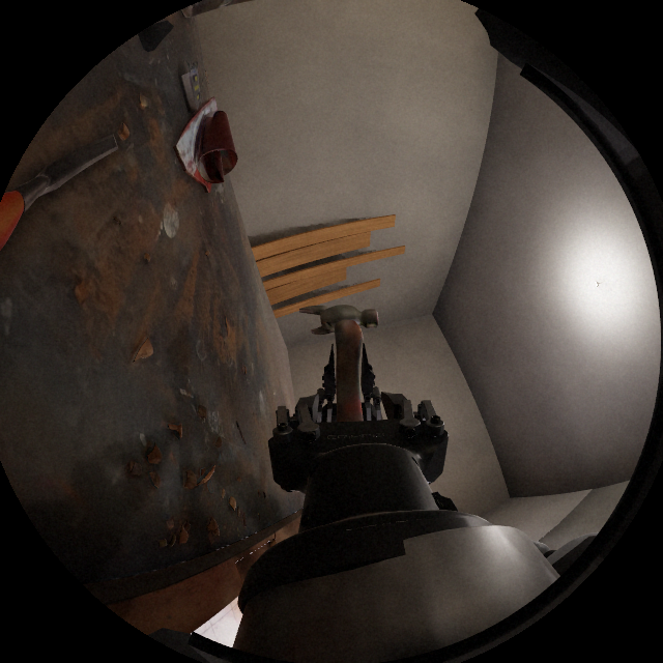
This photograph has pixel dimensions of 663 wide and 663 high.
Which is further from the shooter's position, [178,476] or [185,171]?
[185,171]

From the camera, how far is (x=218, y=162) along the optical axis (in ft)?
0.987

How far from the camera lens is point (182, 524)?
127 millimetres

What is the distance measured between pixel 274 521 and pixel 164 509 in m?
0.291

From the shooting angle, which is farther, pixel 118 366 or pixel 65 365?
pixel 118 366

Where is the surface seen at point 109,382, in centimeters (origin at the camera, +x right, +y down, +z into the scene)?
(-14.3, 3.3, 10.9)

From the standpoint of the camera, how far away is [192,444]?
0.191 meters

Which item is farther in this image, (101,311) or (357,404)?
(357,404)

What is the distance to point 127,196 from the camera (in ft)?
0.447

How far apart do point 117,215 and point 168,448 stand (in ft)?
0.631

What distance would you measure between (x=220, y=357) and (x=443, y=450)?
31.0 cm

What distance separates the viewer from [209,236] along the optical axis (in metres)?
0.352

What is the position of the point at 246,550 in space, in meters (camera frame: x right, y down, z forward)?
(-0.077, 0.198, 0.149)

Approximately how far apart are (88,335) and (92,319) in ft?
0.037

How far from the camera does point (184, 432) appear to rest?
0.186m

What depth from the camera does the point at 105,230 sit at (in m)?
0.113

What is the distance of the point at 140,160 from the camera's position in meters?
0.145
